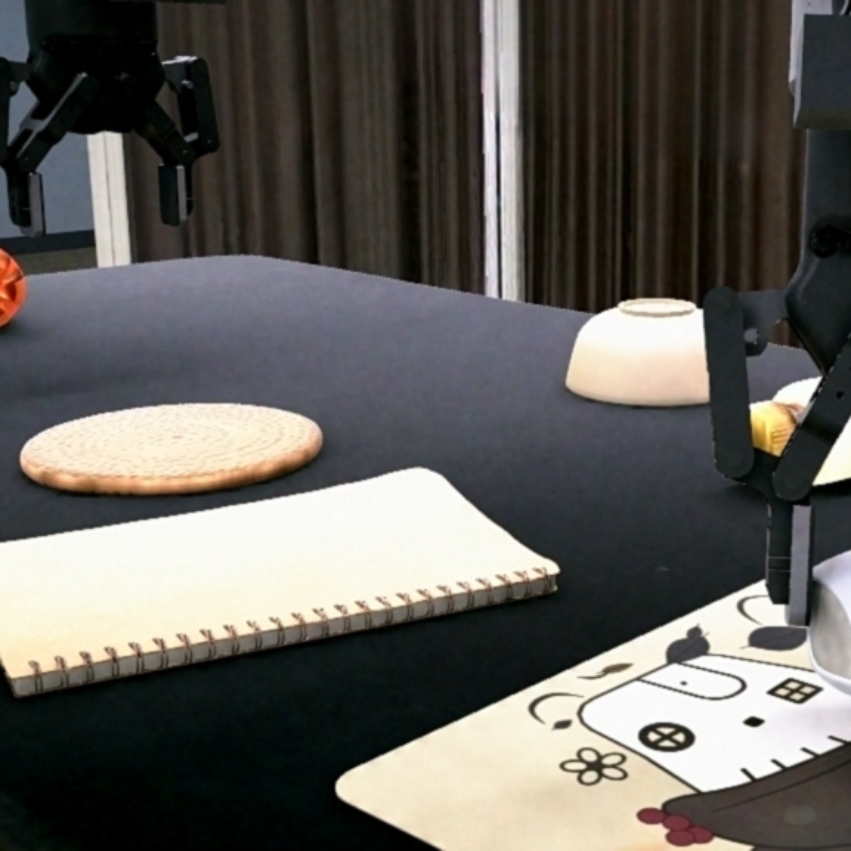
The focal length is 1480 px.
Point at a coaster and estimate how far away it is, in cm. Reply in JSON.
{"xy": [241, 448], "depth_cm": 78.1}
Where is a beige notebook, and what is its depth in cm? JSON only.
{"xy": [86, 631], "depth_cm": 54.6}
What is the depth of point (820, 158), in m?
0.455
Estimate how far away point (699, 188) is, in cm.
167.9
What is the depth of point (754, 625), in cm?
56.9
